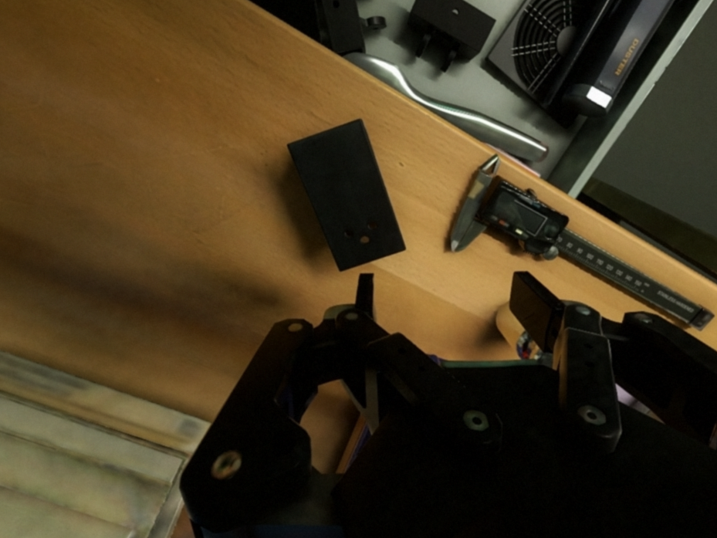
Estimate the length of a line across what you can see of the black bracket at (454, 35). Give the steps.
True size ~ 7.5 cm
Edge pixels: (410, 10), (480, 50)
Apparent size = sqrt((480 - 410)**2 + (50 - 10)**2) = 81 px
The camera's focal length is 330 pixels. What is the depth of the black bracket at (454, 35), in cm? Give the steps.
Distance = focal length * true size / apparent size = 330 * 7.5 / 81 = 30.6 cm
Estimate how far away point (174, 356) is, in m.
0.270
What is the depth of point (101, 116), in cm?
21.6
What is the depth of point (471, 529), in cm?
4.1
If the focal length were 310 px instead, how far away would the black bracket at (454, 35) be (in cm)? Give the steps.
Distance = focal length * true size / apparent size = 310 * 7.5 / 81 = 28.7 cm
